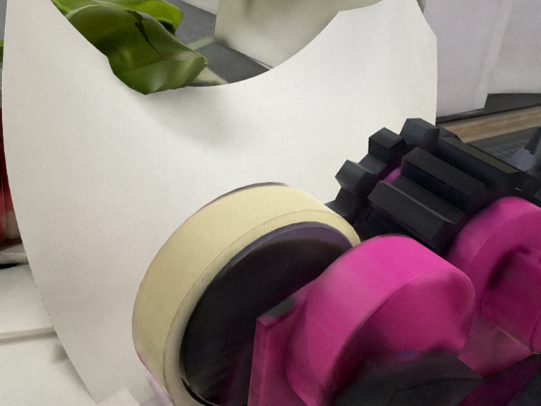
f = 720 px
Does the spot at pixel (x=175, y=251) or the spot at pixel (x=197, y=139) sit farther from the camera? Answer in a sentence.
Of the spot at pixel (x=175, y=251) and the spot at pixel (x=197, y=139), the one with the larger depth is the spot at pixel (x=197, y=139).

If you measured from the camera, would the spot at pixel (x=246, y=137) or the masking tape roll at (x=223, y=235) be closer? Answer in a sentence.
Depth-wise, of the spot at pixel (x=246, y=137) and the masking tape roll at (x=223, y=235), the nearer is the masking tape roll at (x=223, y=235).

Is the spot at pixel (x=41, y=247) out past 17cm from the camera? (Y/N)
Y

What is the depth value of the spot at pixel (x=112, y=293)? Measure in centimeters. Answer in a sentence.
The camera sees the spot at pixel (x=112, y=293) at a depth of 34.5cm.

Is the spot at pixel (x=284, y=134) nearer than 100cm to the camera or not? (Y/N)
Y

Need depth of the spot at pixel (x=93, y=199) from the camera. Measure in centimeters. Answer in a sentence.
In this image, the depth of the spot at pixel (x=93, y=199) is roughly 37.8cm.

